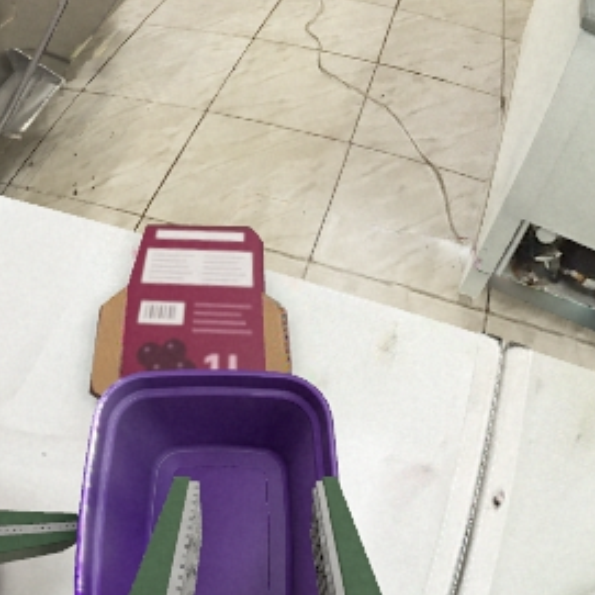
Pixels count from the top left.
**Question:** What's the range from the camera to pixel (3, 77)? A rough figure will do. Don't use digits.
**Answer:** one hundred fifty-two centimetres

**Question:** Which one is more distant from the lens: pixel (508, 367) or pixel (229, 455)?
**Answer:** pixel (508, 367)

**Question:** Depth check: which is nearer the camera, pixel (266, 299) or pixel (231, 552)?
**Answer:** pixel (231, 552)

**Question:** depth of pixel (126, 560)
A rough figure will do. Don't use digits.
**Answer:** twenty-seven centimetres

**Question:** Give me the range from the camera to pixel (268, 503). A rough figure will do. Don't use digits.
**Answer:** thirty-two centimetres

**Question:** In three-dimensional space, how far apart are pixel (266, 299) and pixel (231, 552)? A rough figure will do. Don't use digits.
**Answer:** twenty centimetres

